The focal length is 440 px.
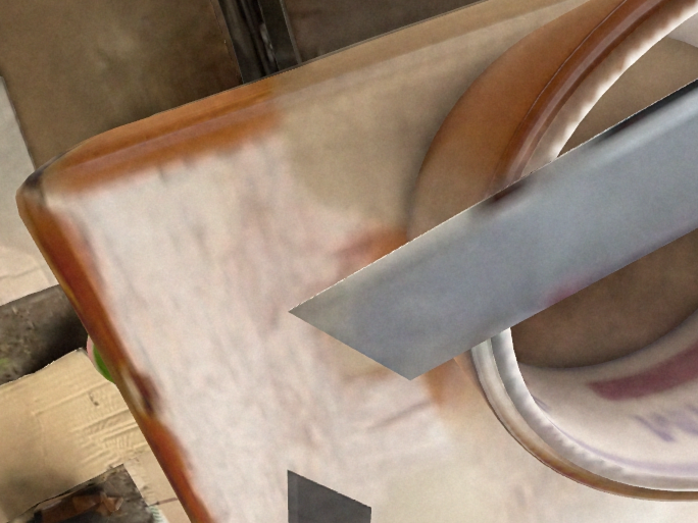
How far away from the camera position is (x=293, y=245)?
0.104 metres

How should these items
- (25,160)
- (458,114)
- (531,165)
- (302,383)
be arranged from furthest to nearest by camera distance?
(25,160) > (302,383) > (458,114) > (531,165)

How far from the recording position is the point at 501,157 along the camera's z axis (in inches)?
2.46

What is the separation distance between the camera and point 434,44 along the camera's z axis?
0.321 feet

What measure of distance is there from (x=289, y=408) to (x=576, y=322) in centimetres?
7.8

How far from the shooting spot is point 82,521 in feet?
1.673

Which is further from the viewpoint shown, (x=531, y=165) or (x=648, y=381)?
(x=648, y=381)

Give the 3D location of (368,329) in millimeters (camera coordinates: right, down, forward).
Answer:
(3, 10, 64)

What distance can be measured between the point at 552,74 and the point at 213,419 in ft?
0.355

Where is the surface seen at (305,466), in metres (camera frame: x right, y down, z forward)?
(-0.013, 0.061, 0.123)

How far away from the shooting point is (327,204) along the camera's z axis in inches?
4.02

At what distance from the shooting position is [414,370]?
0.067m

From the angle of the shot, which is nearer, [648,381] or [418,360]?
[418,360]

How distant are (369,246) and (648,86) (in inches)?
2.57

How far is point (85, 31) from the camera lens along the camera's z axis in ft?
1.435

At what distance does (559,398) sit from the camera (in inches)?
3.98

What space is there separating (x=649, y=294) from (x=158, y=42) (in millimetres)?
477
